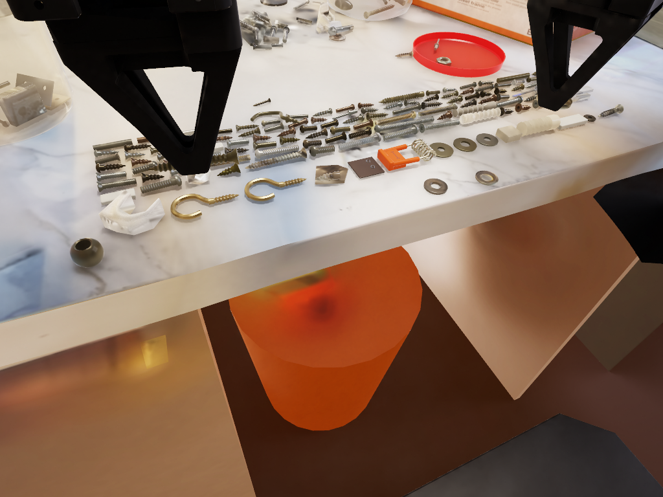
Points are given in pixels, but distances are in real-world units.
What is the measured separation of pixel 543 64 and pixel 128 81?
0.878ft

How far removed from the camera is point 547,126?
0.379 meters

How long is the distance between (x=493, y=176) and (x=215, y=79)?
0.236m

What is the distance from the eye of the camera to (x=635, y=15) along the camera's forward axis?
0.784 feet

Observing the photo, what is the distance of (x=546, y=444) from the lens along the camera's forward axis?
2.212ft

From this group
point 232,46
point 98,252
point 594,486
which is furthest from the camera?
point 594,486

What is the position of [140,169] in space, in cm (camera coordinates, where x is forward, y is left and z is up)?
(31.3, 14.1, 5.9)

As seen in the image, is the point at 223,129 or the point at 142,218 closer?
the point at 142,218

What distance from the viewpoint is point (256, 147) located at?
0.340 metres

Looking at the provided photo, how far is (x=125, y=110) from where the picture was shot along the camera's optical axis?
183 millimetres

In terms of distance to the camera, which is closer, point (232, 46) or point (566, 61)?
point (232, 46)

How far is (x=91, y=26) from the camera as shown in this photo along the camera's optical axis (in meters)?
0.151

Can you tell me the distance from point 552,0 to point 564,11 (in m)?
0.013

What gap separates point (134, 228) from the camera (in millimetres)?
270

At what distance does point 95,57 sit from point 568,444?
2.610 ft

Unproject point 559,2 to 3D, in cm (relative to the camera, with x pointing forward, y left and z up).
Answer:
(26.0, -14.0, 15.0)

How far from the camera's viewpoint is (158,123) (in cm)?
19.5

